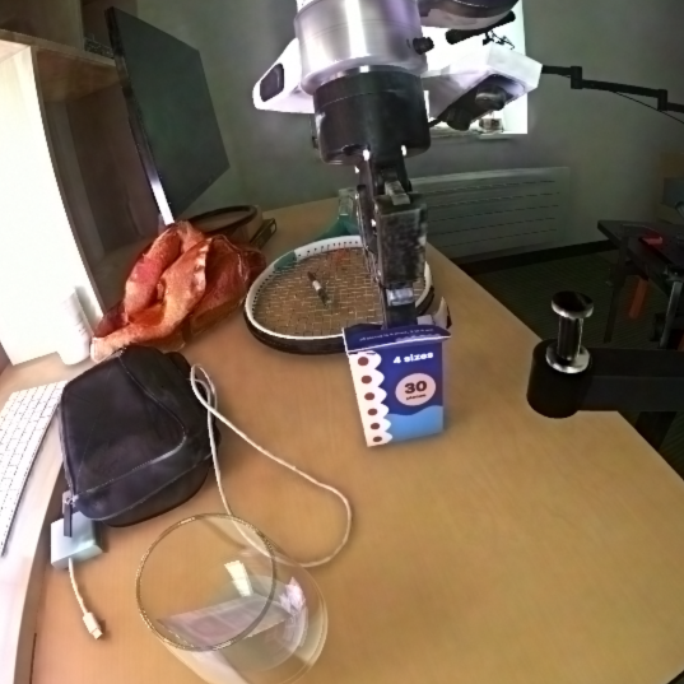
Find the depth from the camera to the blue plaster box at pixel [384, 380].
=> about 30.5 cm
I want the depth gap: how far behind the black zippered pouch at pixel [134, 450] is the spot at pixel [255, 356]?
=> about 18.6 cm
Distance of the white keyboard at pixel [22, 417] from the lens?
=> about 41.5 cm
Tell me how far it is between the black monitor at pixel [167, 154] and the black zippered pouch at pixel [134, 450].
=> about 42.9 cm
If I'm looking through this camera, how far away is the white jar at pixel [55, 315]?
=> about 47.3 cm
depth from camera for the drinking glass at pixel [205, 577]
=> about 23.0 cm
